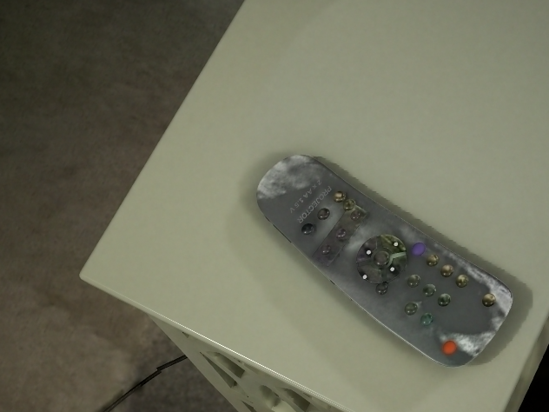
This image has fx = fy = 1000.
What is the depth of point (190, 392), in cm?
172.4
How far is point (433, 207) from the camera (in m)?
0.58
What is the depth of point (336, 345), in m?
0.56
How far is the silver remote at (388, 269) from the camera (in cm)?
57.1
